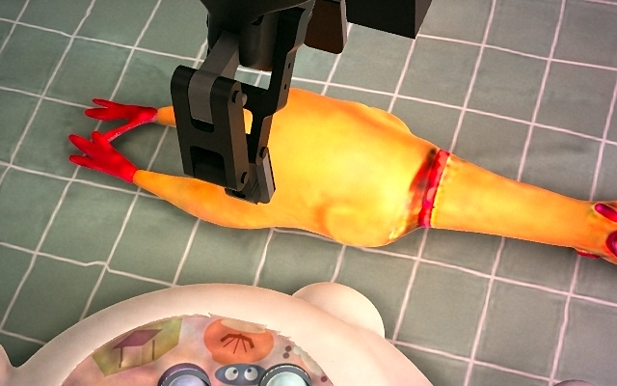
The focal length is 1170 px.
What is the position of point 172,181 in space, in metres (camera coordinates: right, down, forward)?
(-0.072, -0.006, 0.618)

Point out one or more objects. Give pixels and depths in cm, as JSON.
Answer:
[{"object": "yellow rubber chicken", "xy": [365, 193], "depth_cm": 56.6}]

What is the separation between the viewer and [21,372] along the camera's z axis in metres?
0.54

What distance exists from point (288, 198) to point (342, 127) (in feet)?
0.14

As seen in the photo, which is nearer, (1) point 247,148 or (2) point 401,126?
(1) point 247,148

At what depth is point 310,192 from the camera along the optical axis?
22.39 inches

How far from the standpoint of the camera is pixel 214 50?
45.1cm

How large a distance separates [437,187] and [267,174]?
0.339 feet

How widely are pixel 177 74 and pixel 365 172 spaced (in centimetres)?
15.1

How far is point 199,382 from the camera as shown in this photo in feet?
1.70

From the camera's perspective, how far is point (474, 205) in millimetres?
573

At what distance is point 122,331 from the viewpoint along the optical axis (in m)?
0.54

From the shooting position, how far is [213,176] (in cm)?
47.6

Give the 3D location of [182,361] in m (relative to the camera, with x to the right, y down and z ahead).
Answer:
(-0.057, 0.076, 0.528)

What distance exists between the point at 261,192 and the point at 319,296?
0.07 meters

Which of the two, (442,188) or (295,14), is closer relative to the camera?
(295,14)

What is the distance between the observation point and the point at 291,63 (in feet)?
1.57

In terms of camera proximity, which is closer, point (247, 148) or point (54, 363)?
point (247, 148)
